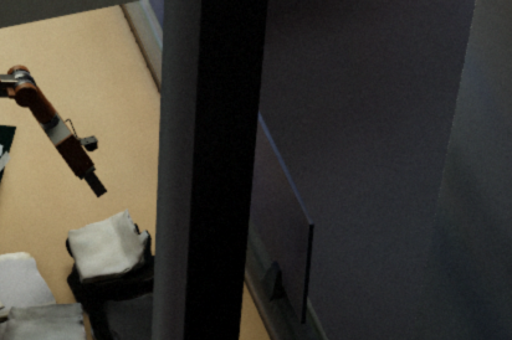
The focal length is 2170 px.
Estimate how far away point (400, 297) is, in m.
5.496
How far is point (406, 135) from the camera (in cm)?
587.5
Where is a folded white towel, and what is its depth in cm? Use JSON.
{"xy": [111, 247], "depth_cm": 446.4}
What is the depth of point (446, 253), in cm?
482.8
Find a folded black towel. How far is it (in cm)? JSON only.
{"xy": [127, 283], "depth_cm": 441.9}
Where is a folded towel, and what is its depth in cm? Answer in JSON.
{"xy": [15, 288], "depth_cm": 443.5}
